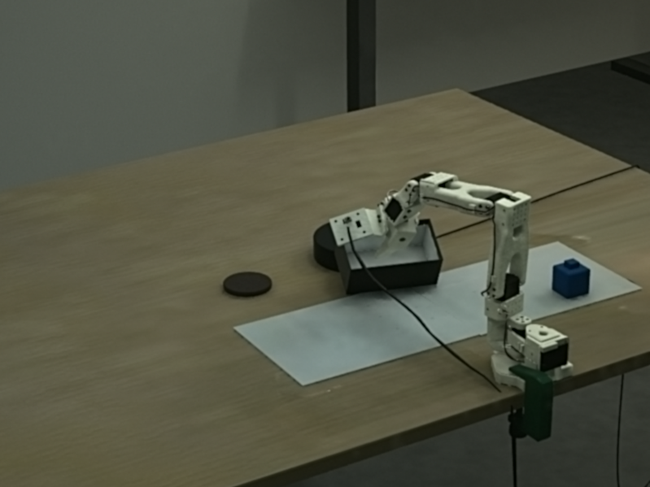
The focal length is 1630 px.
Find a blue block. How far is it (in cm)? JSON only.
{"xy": [569, 271], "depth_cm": 246.5}
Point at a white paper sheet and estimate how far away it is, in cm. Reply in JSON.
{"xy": [326, 339], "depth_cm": 238.7}
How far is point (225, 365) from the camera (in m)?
2.331
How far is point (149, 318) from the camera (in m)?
2.477
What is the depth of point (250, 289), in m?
2.532
